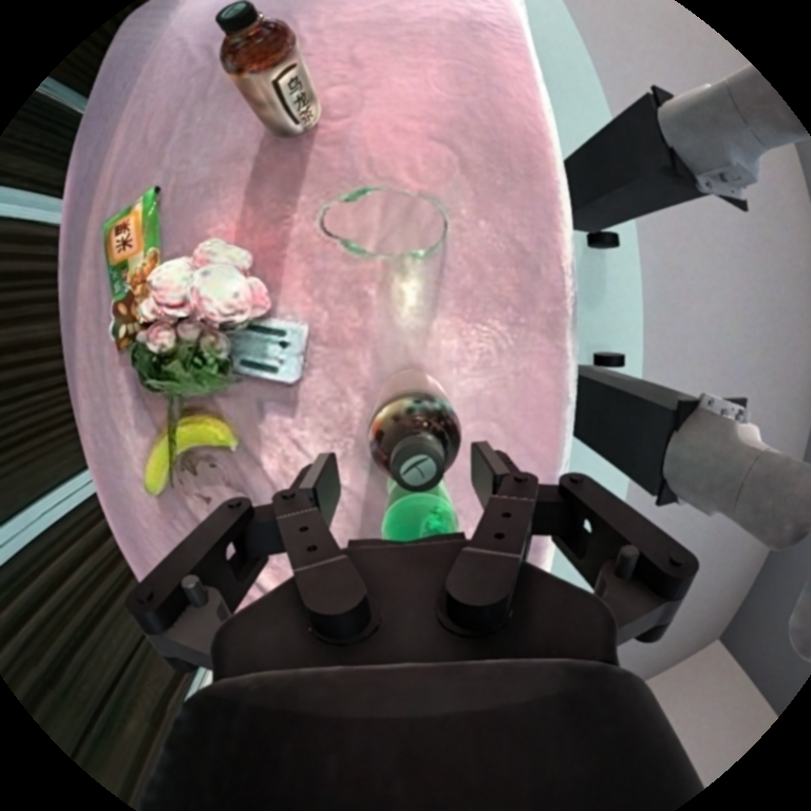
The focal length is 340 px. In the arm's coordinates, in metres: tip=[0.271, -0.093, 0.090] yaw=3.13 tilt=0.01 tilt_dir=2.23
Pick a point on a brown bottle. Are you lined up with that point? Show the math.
Brown bottle: pixel (415, 407)
Going straight down, the gripper lands at: (403, 448)
Offset right in the picture ≈ 0.009 m
Offset up in the picture ≈ 0.013 m
Picture right, in the arm's axes = (cos(yaw), sin(yaw)) = (cos(3.13), sin(3.13)) = (-1.000, 0.012)
Picture up, in the arm's axes = (-sin(yaw), cos(yaw)) = (-0.012, -1.000)
Move = offset right · picture right + offset up · picture up = 0.009 · (-1.000, 0.012) + 0.013 · (-0.012, -1.000) = (-0.009, -0.013) m
Target = tip + move = (0.271, -0.093) + (-0.009, -0.013) = (0.262, -0.106) m
Distance to move = √((-0.009)² + (-0.013)²) = 0.016 m
Lined up (within 0.02 m)? 0.016 < 0.02, so yes
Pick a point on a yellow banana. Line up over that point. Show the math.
Yellow banana: pixel (205, 431)
Going straight down, the gripper lands at: (403, 448)
Offset right in the picture ≈ -0.223 m
Offset up in the picture ≈ -0.030 m (measured parallel to the ground, though from here the point appears above the landing spot)
Picture right, in the arm's axes = (cos(yaw), sin(yaw)) = (cos(3.13), sin(3.13)) = (-1.000, 0.012)
Picture up, in the arm's axes = (-sin(yaw), cos(yaw)) = (-0.012, -1.000)
Move = offset right · picture right + offset up · picture up = -0.223 · (-1.000, 0.012) + (-0.030) · (-0.012, -1.000) = (0.223, 0.027) m
Target = tip + move = (0.271, -0.093) + (0.223, 0.027) = (0.494, -0.066) m
Distance to move = √(0.223² + 0.027²) = 0.225 m
Lined up already (within 0.02 m)? 0.225 ≥ 0.02, so no
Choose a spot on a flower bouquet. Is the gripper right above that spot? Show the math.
Flower bouquet: pixel (170, 294)
Going straight down, the gripper lands at: (403, 448)
Offset right in the picture ≈ -0.197 m
Offset up in the picture ≈ 0.116 m
Picture right, in the arm's axes = (cos(yaw), sin(yaw)) = (cos(3.13), sin(3.13)) = (-1.000, 0.012)
Picture up, in the arm's axes = (-sin(yaw), cos(yaw)) = (-0.012, -1.000)
Move = offset right · picture right + offset up · picture up = -0.197 · (-1.000, 0.012) + 0.116 · (-0.012, -1.000) = (0.196, -0.118) m
Target = tip + move = (0.271, -0.093) + (0.196, -0.118) = (0.467, -0.211) m
Distance to move = √(0.196² + (-0.118)²) = 0.229 m
Lined up (within 0.02 m)? 0.229 ≥ 0.02, so no
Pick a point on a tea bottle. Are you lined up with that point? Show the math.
Tea bottle: pixel (290, 113)
Going straight down, the gripper lands at: (403, 448)
Offset right in the picture ≈ -0.087 m
Offset up in the picture ≈ 0.292 m
Picture right, in the arm's axes = (cos(yaw), sin(yaw)) = (cos(3.13), sin(3.13)) = (-1.000, 0.012)
Picture up, in the arm's axes = (-sin(yaw), cos(yaw)) = (-0.012, -1.000)
Move = offset right · picture right + offset up · picture up = -0.087 · (-1.000, 0.012) + 0.292 · (-0.012, -1.000) = (0.083, -0.293) m
Target = tip + move = (0.271, -0.093) + (0.083, -0.293) = (0.354, -0.386) m
Distance to move = √(0.083² + (-0.293)²) = 0.305 m
Lined up (within 0.02 m)? 0.305 ≥ 0.02, so no
